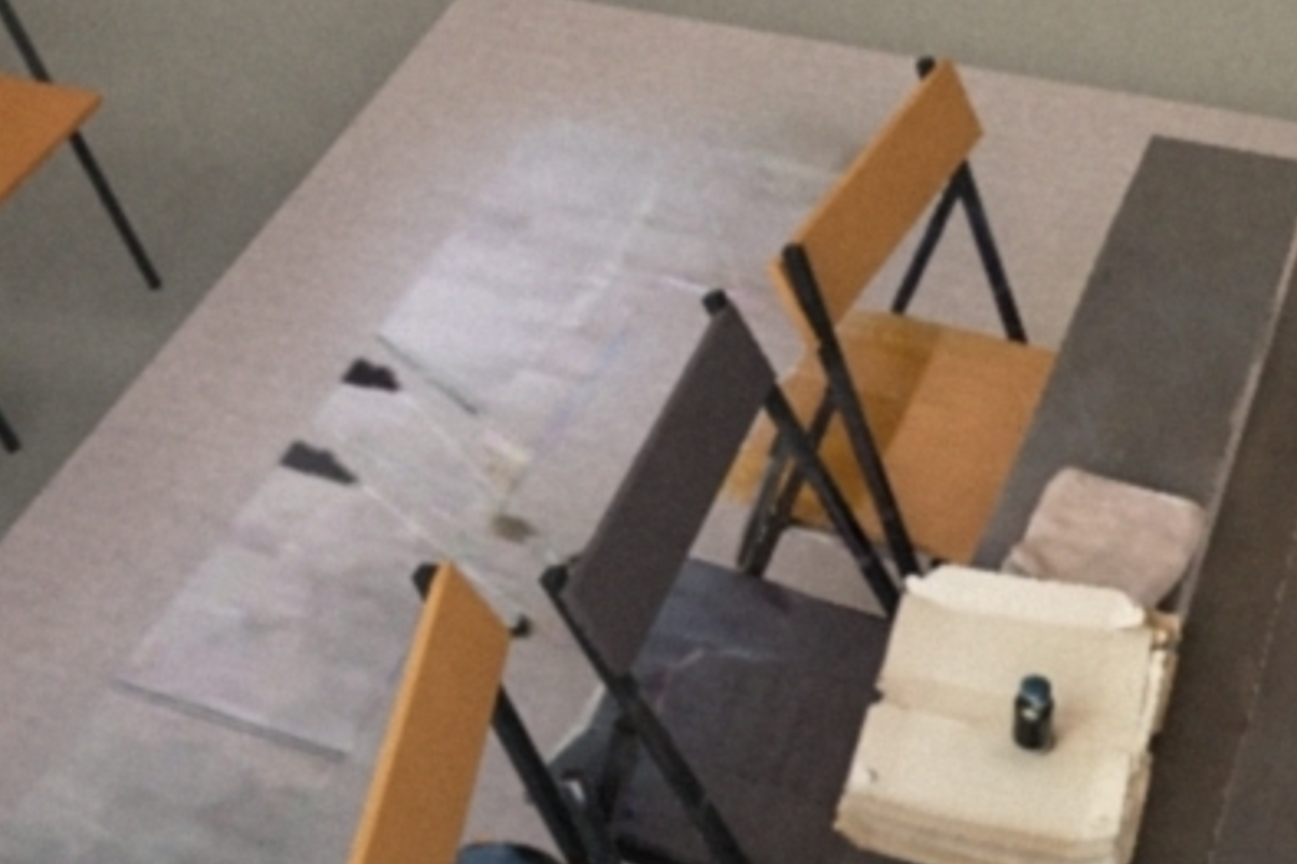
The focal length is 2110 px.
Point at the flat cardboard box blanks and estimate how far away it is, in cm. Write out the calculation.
Location: (967, 655)
Edges: (877, 683), (1132, 731)
Span in pixels = sqrt((1132 - 877)^2 + (731 - 683)^2) = 259 px
Real span ≈ 26.7 cm
Depth = focal length * real span / span in pixels = 2110 * 26.7 / 259 = 217.5 cm
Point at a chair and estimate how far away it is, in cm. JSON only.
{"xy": [668, 767], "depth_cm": 225.1}
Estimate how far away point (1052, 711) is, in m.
2.122
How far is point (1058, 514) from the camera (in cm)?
240.2
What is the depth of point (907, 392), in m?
2.951
